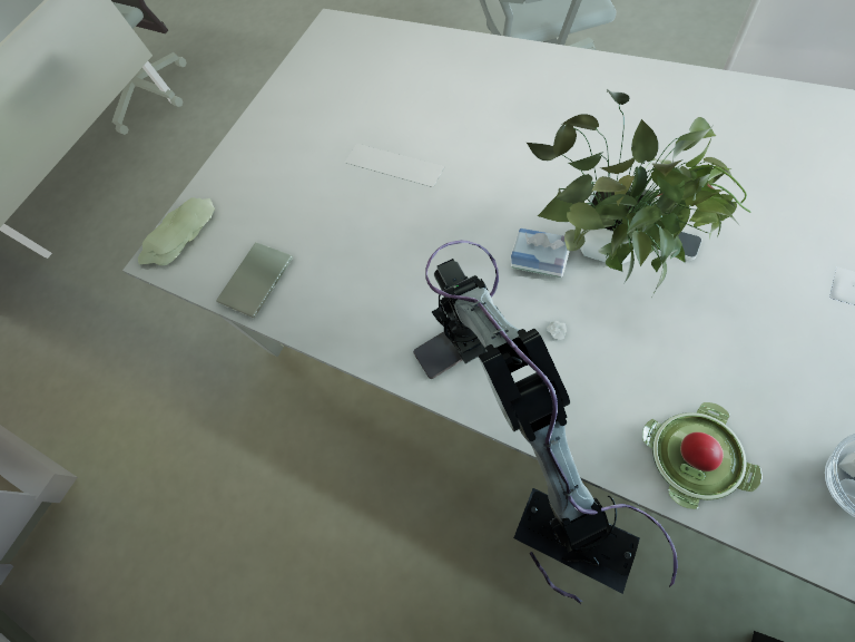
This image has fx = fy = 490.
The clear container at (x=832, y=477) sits 845 millimeters from the camera.
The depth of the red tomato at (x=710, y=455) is 890 millimeters.
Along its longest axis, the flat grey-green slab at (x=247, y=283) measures 197 millimeters.
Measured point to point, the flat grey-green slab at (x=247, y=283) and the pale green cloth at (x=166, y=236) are 316 millimeters apart.
